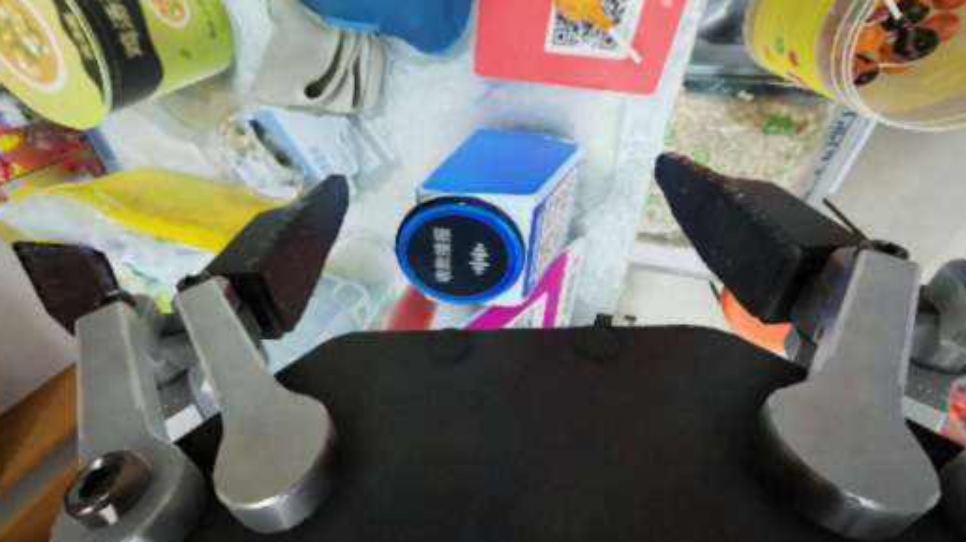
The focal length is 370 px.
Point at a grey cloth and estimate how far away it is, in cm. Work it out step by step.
Pixel: (293, 66)
Edge pixels: (270, 35), (386, 53)
Span in the image = √((386 - 270)² + (53 - 35)²) = 117 px
True span ≈ 7.8 cm
Depth = focal length × true span / span in the image = 370 × 7.8 / 117 = 24.7 cm
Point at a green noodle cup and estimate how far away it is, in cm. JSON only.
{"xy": [167, 19], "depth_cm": 24.1}
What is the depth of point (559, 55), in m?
0.24
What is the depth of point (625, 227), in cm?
28.9
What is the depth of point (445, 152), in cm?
30.0
